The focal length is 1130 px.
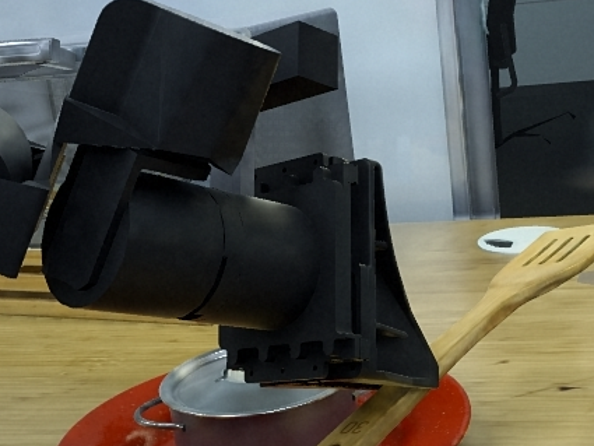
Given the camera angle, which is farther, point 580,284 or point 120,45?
point 580,284

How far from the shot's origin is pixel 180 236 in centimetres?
44.1

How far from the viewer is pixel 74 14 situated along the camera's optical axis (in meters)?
1.362

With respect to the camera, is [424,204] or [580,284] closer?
[580,284]

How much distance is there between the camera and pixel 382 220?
524 mm

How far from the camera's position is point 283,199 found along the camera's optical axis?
20.42 inches

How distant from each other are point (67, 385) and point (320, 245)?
450mm

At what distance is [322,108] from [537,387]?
0.399 metres

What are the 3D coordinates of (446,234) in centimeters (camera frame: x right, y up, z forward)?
(15.6, -1.2, 117.6)

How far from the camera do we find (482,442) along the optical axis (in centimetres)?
70.2

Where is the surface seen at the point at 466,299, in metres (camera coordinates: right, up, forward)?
(0.144, -0.066, 0.966)

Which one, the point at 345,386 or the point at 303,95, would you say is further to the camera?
the point at 345,386

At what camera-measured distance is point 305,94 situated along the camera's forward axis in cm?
50.2

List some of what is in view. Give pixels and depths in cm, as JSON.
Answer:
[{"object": "wooden slotted spatula", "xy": [541, 262], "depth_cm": 68.3}]

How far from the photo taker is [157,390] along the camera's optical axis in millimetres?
798

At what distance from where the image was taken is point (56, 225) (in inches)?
17.75

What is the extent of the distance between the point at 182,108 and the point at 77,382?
517 mm

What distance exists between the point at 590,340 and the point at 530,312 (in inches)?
3.23
